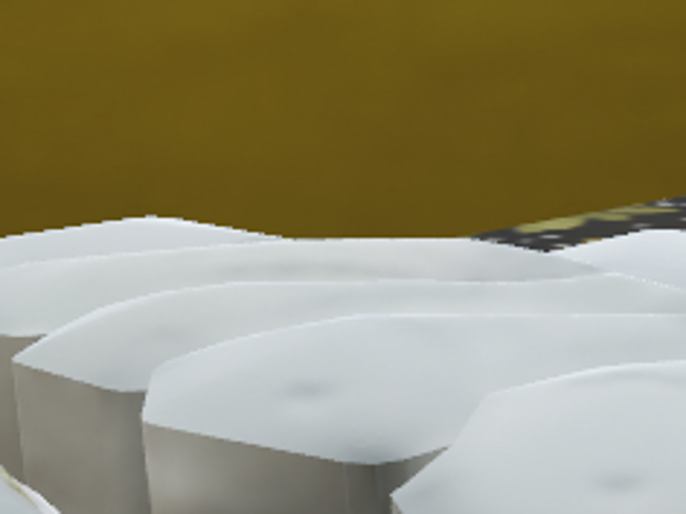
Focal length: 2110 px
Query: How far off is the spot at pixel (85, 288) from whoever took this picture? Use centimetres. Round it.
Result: 22 cm
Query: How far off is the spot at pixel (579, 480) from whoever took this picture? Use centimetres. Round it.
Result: 15 cm
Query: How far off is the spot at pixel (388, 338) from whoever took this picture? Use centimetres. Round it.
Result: 18 cm
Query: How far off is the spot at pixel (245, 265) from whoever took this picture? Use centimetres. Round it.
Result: 23 cm
